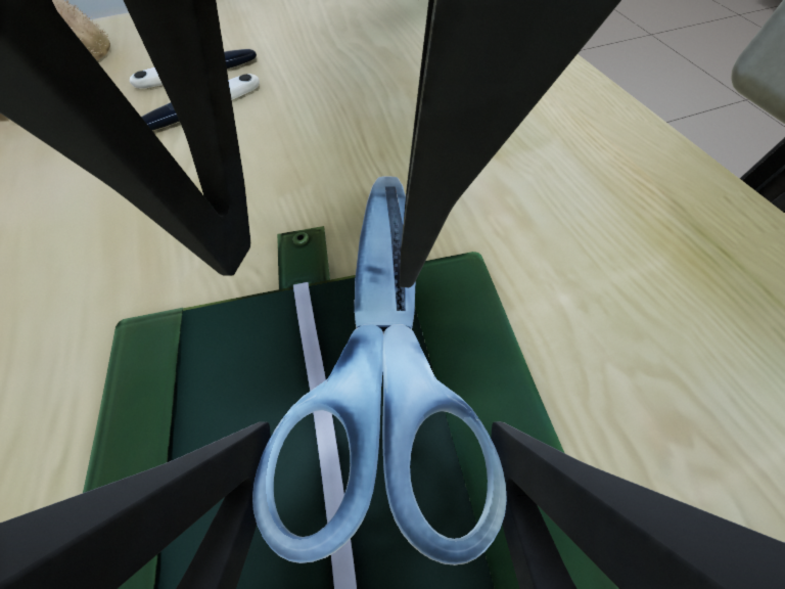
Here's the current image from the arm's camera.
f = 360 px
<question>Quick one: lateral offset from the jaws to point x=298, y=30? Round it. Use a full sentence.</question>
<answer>Lining my fingers up with point x=298, y=30 takes a sideways move of 4 in left.</answer>
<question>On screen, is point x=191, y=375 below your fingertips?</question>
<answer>No.</answer>
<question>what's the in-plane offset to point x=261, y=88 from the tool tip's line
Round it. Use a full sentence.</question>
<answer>To point right at point x=261, y=88, I need to shift 5 in left and 7 in up.</answer>
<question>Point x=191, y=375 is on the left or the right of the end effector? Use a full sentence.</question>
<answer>With the gripper as reference, point x=191, y=375 sits to the left.</answer>
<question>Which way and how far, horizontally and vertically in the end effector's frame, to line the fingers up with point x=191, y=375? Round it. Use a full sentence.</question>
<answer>Aligning the claw with point x=191, y=375 in the tool frame takes 4 in left and 1 in down.</answer>
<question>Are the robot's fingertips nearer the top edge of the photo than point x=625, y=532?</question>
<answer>Yes.</answer>
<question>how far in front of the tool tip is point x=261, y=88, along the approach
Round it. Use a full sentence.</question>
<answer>Moving straight along its axis, the tool tip reaches the level of point x=261, y=88 after 11 in.</answer>
